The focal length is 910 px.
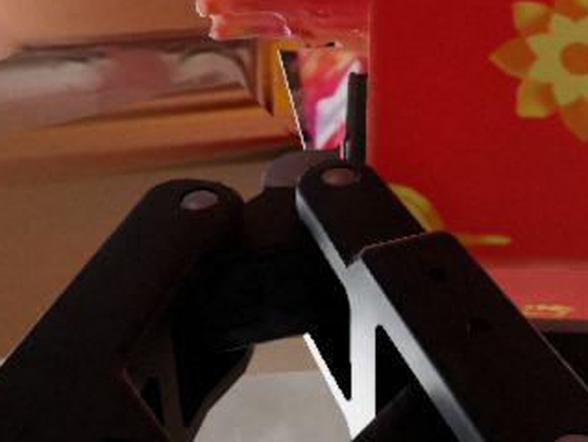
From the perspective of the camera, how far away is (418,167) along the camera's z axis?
12.8cm

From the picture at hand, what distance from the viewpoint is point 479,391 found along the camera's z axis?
0.270 feet

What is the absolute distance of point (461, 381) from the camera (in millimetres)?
84

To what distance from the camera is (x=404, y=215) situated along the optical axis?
0.374ft

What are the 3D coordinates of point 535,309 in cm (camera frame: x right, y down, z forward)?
(4.0, 1.5, 15.1)

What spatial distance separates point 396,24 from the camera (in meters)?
0.135

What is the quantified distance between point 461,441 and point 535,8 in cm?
7.5

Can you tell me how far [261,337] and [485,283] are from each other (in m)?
0.040

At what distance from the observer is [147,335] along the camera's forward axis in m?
0.100

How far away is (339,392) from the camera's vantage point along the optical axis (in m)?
0.122

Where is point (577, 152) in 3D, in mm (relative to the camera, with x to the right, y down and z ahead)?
(41, -10, 127)

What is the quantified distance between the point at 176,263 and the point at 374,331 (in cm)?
2.5

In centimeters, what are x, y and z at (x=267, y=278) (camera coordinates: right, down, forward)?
(-0.3, 0.7, 12.1)

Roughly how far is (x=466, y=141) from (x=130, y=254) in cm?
5.0

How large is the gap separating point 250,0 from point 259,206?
914 millimetres

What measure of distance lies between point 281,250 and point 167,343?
2.0cm

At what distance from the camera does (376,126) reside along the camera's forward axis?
130 mm

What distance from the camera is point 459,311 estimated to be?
0.300 ft
